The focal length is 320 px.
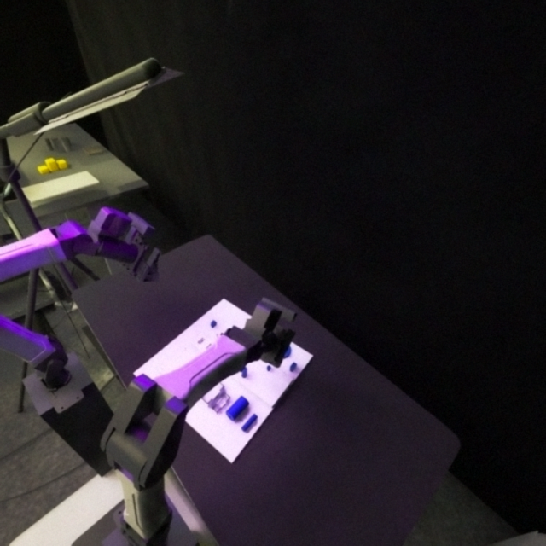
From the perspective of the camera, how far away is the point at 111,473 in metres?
1.208

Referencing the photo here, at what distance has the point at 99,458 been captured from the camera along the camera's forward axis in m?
1.123

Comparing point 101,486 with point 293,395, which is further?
point 101,486

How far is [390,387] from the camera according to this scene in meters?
0.951

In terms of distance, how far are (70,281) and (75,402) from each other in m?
0.488

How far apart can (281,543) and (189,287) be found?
809mm

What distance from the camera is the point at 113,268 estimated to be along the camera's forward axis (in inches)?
81.12

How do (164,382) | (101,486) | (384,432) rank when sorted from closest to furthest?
1. (164,382)
2. (384,432)
3. (101,486)

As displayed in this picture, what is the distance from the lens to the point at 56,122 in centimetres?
63.2

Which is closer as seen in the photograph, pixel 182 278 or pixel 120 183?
pixel 182 278

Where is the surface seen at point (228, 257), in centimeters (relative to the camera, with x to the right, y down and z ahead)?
(-19.0, -6.7, 134.5)

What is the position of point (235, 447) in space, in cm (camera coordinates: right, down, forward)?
(-9.3, 43.9, 79.7)

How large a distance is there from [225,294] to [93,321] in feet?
1.471

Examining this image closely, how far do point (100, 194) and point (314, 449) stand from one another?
5.240 ft

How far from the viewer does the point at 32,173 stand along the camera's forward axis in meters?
1.803

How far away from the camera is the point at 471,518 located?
136.5cm

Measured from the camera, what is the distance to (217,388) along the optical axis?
2.978 ft
